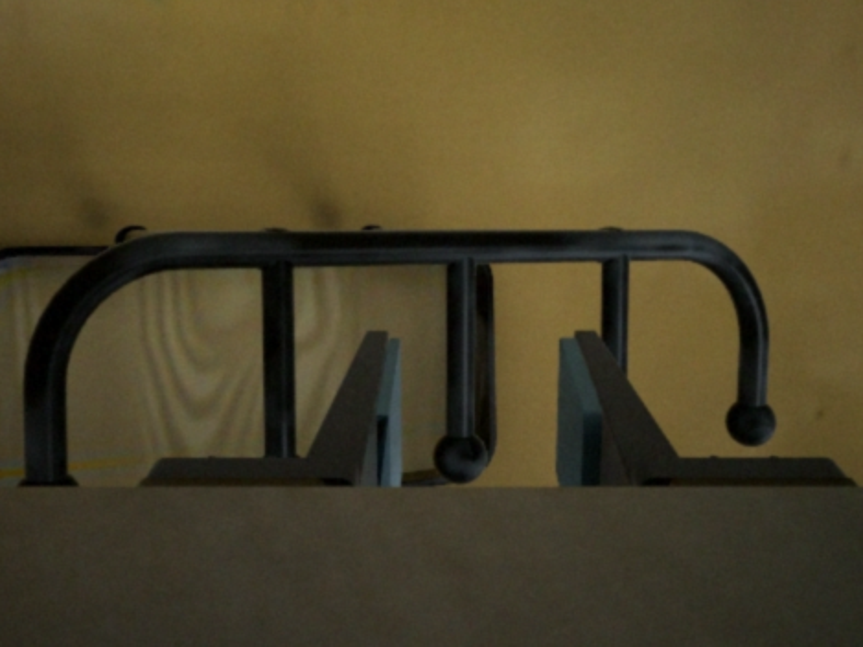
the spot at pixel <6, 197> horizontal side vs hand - Left
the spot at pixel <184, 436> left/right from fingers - Left 10 cm
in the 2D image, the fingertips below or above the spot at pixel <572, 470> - Above
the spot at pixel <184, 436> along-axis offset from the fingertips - 17 cm
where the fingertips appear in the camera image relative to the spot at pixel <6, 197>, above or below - Below
